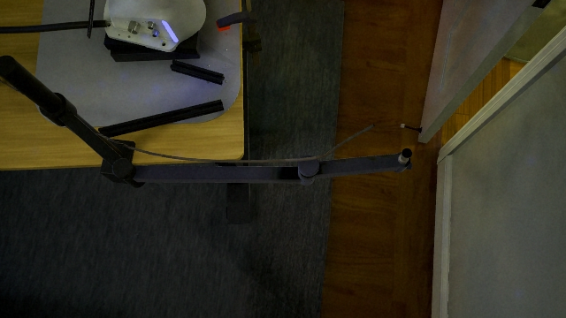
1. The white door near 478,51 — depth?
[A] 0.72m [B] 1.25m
B
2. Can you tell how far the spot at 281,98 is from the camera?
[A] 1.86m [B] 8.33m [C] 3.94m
A
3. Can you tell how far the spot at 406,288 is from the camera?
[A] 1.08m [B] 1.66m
B
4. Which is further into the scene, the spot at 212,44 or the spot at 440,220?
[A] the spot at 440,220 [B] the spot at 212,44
A
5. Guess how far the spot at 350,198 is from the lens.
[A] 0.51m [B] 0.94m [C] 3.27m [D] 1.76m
D
